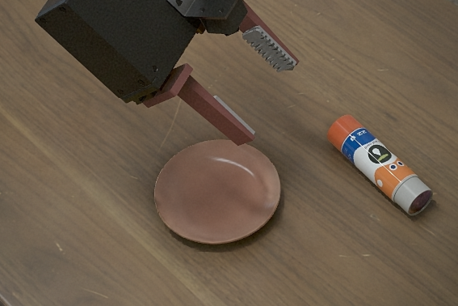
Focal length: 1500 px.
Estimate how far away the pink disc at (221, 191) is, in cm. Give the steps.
Physical size ≈ 9.8 cm
Edges: (154, 191), (280, 191)
Size in the image = 280 - 154 = 126 px
Depth = focal length × physical size / size in the image = 1500 × 9.8 / 126 = 116.7 cm
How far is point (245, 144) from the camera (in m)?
1.190
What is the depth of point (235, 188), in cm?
117.8
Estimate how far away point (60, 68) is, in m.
1.274
